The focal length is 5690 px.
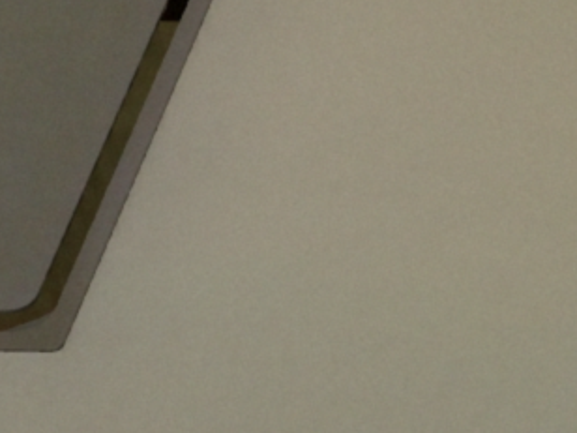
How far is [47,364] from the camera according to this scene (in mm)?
1926

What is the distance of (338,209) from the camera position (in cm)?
196.7

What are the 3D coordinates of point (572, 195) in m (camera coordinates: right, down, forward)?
(0.097, -0.007, 1.949)

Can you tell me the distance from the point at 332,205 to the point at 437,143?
46 millimetres

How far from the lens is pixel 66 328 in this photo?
1.937 metres

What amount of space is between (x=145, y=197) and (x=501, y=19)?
15.0cm

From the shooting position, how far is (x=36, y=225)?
1.988 meters

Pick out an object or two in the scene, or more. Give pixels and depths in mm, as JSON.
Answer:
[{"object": "hatch", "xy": [27, 47], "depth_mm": 2079}]

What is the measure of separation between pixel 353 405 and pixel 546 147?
146mm

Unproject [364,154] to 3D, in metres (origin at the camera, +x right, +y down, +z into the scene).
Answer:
(0.027, -0.022, 1.990)

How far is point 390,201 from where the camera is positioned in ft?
6.448

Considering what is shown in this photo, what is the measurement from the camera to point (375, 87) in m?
2.022

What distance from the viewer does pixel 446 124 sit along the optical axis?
1996 millimetres

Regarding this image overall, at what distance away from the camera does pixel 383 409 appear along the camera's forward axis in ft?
6.146
